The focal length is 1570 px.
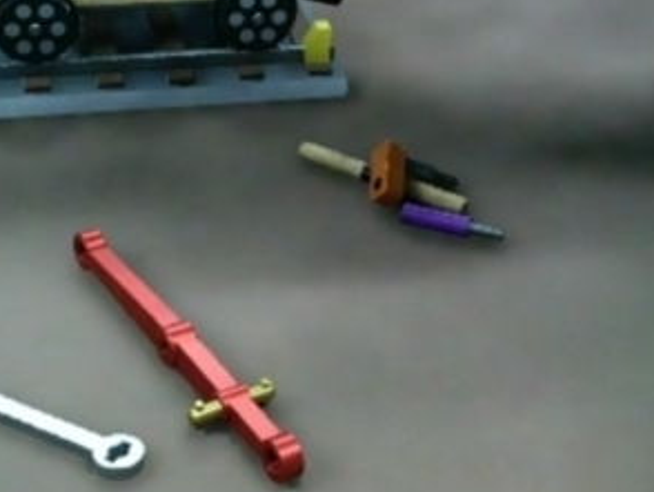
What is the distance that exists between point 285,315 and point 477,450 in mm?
134

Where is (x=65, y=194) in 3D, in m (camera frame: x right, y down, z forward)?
(-0.145, -0.029, 0.879)

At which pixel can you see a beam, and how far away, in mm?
[163,335], 738 mm

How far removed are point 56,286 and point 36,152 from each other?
5.58 inches

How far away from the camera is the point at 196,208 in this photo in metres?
0.87

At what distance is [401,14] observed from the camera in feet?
3.64

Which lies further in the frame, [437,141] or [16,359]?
[437,141]

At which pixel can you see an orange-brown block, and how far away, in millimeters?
(383, 165), 872 millimeters

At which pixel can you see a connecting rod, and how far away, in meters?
(34,419), 0.699 meters

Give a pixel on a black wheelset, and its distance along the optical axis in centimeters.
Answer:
(25, 30), 94.8 centimeters

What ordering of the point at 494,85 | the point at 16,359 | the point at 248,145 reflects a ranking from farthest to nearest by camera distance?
the point at 494,85
the point at 248,145
the point at 16,359

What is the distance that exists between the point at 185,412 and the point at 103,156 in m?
0.24

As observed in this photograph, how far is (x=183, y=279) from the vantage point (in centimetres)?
81.1

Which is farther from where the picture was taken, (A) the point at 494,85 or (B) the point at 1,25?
(A) the point at 494,85

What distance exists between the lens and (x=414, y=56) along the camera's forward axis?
3.447 ft

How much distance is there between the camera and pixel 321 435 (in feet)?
2.33

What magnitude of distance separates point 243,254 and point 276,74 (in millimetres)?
198

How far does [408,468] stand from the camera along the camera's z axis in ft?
2.27

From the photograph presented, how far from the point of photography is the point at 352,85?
101.0 cm

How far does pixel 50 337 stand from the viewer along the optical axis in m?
0.77

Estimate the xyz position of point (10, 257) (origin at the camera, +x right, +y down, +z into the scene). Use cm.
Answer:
(-16.4, 0.6, 82.3)
